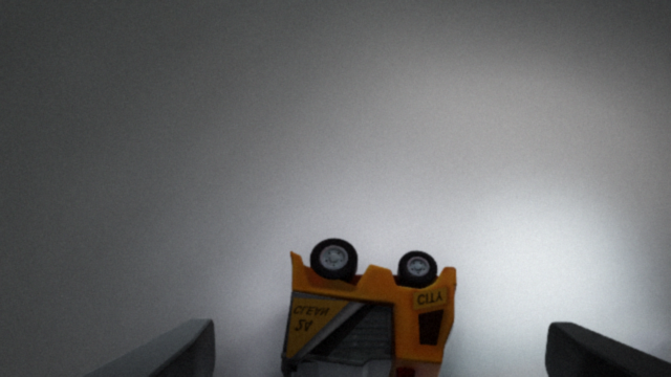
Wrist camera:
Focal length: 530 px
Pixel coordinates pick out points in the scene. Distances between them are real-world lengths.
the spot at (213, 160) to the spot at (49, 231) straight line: 59 mm.
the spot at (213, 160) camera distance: 199 mm.
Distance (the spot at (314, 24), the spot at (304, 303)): 168 mm.
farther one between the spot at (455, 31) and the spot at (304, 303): The spot at (455, 31).
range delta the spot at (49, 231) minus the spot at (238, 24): -81 mm.
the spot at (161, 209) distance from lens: 183 mm.
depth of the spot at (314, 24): 258 mm.
